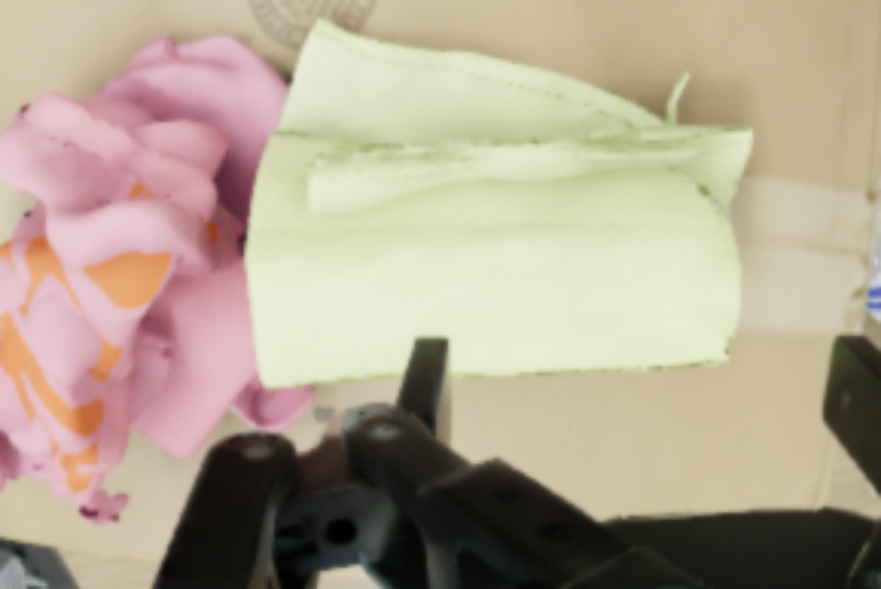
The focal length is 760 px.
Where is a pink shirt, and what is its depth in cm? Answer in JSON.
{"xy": [138, 233], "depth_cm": 21.8}
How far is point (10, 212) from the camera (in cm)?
28.6
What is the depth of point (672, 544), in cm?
9.2
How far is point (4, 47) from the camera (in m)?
0.261
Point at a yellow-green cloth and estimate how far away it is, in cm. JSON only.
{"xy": [504, 218], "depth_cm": 23.1}
